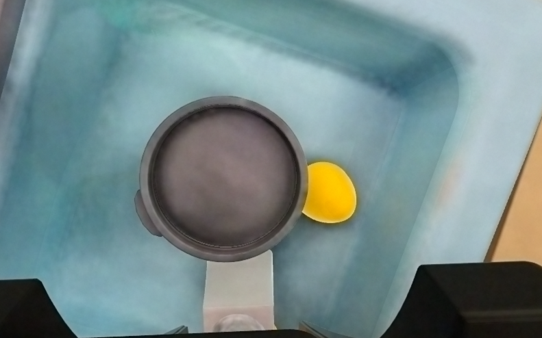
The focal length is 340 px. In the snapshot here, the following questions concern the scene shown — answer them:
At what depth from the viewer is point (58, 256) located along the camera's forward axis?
7.17 inches

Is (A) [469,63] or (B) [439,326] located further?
(A) [469,63]

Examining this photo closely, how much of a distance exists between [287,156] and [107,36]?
0.353 feet

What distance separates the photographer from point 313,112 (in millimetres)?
190

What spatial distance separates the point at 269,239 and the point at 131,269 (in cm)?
10.1

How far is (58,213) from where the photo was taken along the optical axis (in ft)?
0.568

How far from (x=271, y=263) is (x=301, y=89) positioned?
9.4cm

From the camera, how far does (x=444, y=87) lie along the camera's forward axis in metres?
0.155

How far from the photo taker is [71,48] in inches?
5.62

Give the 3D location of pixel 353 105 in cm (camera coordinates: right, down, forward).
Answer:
(4.5, -3.6, 19.1)

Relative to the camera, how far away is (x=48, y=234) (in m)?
0.172

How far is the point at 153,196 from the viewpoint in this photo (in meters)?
0.136

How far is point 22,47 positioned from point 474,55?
0.174m

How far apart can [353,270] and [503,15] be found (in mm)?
138

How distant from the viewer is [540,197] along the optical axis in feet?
0.951

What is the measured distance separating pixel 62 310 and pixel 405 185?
0.196 metres

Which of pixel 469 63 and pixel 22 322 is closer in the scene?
pixel 22 322

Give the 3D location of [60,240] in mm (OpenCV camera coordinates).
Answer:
(-112, 38, 180)

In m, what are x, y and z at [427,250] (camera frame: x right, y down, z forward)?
(0.065, 0.034, 0.147)

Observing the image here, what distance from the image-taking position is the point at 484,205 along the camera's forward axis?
0.146 m
